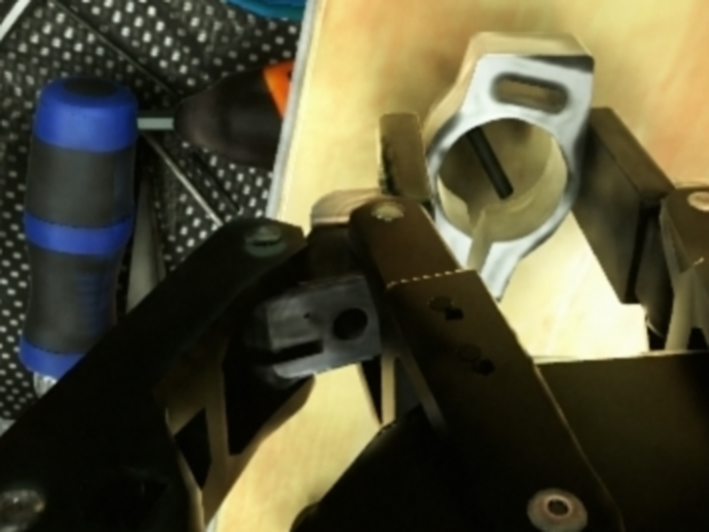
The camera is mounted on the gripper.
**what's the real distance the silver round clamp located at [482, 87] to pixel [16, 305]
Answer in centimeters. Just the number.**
26.0

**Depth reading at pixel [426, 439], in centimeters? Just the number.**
8.7

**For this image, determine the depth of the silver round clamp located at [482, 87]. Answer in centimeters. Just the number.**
14.4

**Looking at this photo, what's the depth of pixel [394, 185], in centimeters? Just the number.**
13.1

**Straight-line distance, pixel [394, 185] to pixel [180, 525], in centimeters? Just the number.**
6.9

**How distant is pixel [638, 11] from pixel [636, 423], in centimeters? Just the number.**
10.5

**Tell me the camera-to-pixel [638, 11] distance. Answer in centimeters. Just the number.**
16.1

